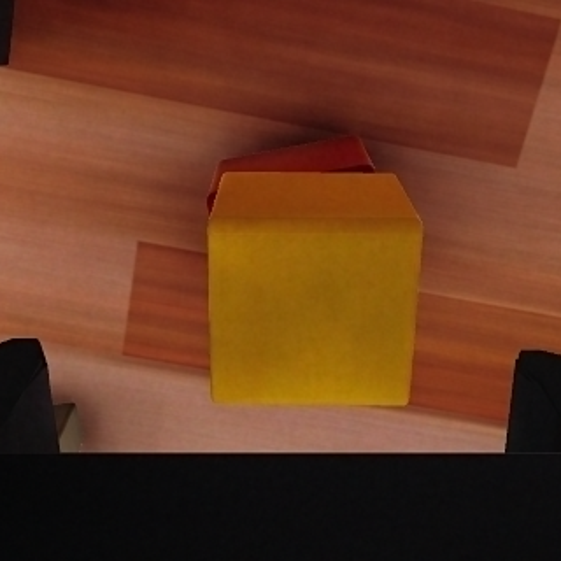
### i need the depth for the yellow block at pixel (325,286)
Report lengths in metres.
0.110 metres

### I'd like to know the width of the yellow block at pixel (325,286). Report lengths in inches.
1.1 inches

